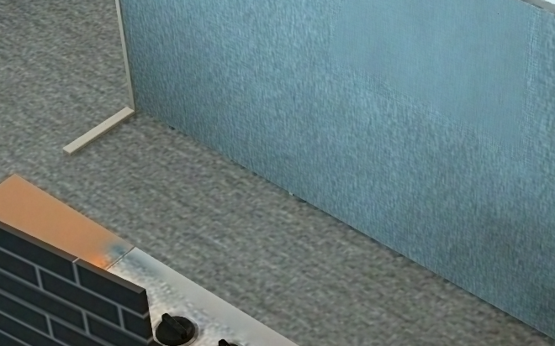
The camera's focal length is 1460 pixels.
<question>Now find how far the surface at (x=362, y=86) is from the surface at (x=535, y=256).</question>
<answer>0.50 metres</answer>
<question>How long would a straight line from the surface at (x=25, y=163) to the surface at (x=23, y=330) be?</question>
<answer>1.46 metres</answer>
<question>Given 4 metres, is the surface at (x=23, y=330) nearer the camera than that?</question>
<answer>yes</answer>
